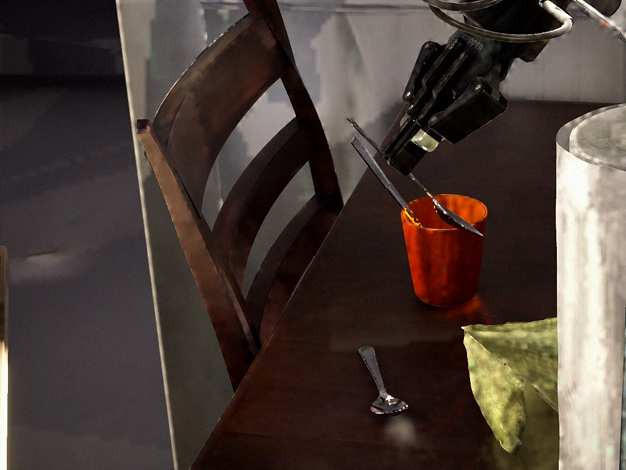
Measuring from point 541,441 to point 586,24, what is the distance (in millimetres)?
747

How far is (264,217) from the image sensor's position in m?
1.437

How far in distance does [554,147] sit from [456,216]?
457mm

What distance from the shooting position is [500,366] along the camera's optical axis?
3.472 feet

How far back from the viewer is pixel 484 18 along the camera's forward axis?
1070 millimetres

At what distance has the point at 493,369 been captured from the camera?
106.3 cm

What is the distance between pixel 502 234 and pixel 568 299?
0.516 metres

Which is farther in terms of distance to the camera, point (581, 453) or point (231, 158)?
point (231, 158)

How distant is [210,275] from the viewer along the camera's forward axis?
122.8 cm

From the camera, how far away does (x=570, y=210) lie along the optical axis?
2.819 ft

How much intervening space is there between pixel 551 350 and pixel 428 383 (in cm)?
12.8

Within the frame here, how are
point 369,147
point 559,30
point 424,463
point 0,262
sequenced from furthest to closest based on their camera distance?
point 369,147 > point 0,262 > point 424,463 > point 559,30

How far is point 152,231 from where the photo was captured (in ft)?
6.473

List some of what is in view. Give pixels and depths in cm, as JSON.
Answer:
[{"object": "yellow-green cloth", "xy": [537, 363], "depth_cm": 106.4}, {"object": "chair", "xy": [191, 152], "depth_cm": 128.2}, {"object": "spoon", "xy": [442, 212], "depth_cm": 114.3}]

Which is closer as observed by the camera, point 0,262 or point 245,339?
point 245,339

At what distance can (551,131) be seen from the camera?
5.392 feet

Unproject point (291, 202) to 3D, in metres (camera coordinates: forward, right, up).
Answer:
(1.900, -0.029, 0.044)

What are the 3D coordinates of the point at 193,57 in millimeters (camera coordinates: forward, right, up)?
(1840, -155, 230)
